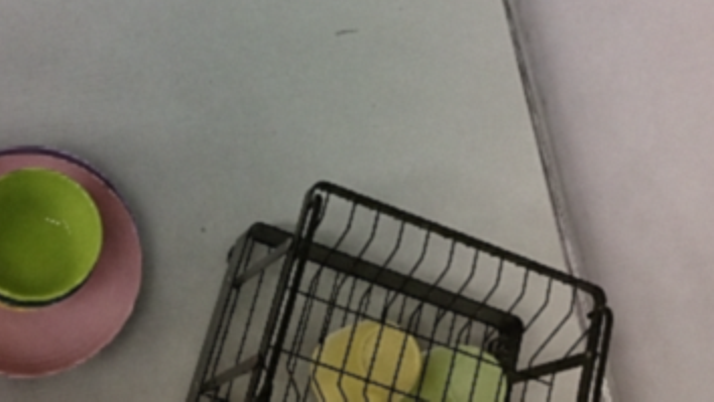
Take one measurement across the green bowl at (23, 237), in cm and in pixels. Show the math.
Real size ≈ 11.0 cm
Opposite edges: (34, 167), (34, 300)
Size in the image = 300 - 167 = 133 px
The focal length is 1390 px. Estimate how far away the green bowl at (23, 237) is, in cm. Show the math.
Depth = focal length · real size / size in the image = 1390 · 11.0 / 133 = 115.0 cm
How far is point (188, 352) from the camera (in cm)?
126.8
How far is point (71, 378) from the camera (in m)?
1.228
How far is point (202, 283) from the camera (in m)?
1.294
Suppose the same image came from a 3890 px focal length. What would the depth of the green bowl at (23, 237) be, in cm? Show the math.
Depth = focal length · real size / size in the image = 3890 · 11.0 / 133 = 321.7 cm
